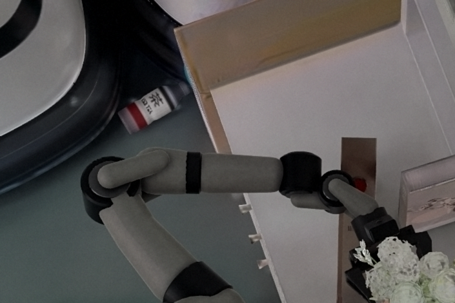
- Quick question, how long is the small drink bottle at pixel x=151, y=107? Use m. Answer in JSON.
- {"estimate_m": 0.15}
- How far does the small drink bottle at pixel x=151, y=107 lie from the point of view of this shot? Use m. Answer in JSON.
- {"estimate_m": 3.58}
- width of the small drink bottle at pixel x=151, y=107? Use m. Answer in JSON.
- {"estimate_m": 0.06}
